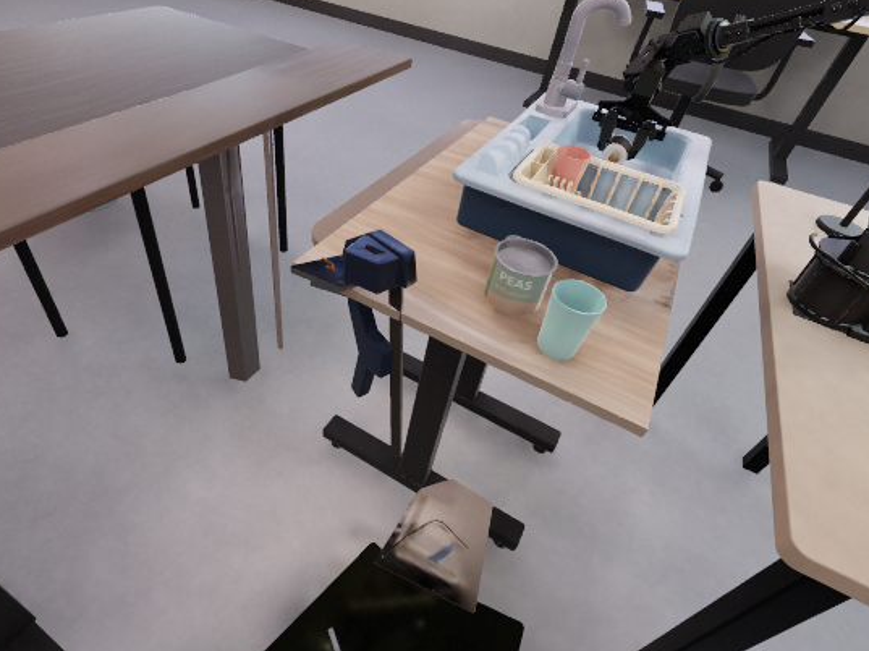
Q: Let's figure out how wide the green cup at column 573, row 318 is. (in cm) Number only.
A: 4.4
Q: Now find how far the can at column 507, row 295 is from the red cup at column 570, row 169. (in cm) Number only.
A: 20.9
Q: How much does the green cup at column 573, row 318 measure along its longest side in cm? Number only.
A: 7.8
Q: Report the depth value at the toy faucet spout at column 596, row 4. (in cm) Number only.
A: 67.7
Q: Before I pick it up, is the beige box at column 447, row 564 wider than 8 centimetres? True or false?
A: true
